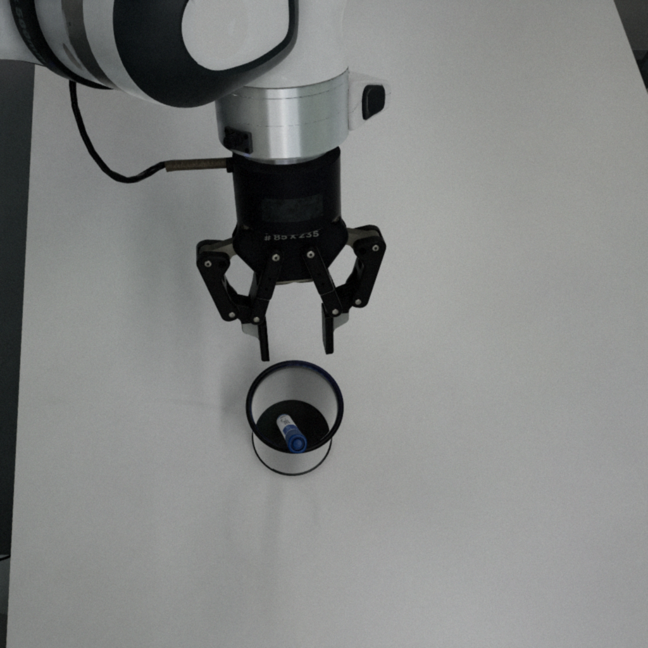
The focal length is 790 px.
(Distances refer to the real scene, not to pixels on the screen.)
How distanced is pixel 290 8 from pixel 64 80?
0.674 metres

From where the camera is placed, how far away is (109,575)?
753mm

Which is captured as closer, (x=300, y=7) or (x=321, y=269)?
(x=300, y=7)

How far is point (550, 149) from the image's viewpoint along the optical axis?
1003 mm

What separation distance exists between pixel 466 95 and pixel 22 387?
2.153 ft

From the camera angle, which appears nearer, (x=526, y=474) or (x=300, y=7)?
(x=300, y=7)

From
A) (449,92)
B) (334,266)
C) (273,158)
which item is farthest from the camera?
(449,92)

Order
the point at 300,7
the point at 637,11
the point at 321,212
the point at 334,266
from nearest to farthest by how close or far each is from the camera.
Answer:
the point at 300,7 → the point at 321,212 → the point at 334,266 → the point at 637,11

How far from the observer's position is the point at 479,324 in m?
0.891

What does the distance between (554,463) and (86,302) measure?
0.536 meters

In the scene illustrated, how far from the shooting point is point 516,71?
1.055m

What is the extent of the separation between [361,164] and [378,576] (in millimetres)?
490

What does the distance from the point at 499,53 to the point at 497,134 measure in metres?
0.139

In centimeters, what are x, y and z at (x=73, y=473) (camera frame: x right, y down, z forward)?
(-25.2, 15.1, 79.2)

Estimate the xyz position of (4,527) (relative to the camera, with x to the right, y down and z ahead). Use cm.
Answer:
(-60.9, 38.7, 149.7)

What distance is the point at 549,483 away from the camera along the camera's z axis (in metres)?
0.818

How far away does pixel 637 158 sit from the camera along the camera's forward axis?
1.005 meters

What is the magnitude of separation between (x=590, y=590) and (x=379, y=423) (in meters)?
0.265

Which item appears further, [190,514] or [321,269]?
[190,514]

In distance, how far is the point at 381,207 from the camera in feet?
3.116

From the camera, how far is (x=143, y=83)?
1.298 feet

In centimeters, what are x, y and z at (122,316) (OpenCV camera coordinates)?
(-22.2, -0.9, 86.8)

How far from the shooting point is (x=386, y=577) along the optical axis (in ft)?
2.519
